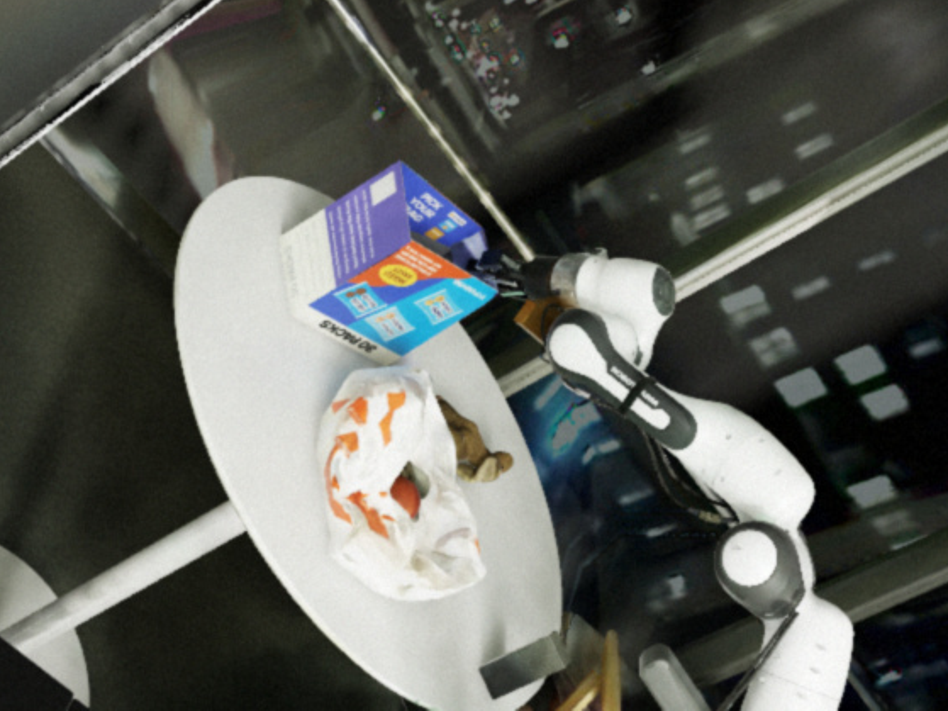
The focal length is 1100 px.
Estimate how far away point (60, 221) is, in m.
2.976
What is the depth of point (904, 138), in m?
3.119
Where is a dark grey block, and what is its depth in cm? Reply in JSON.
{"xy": [519, 664], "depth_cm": 156.7}
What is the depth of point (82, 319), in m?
2.861
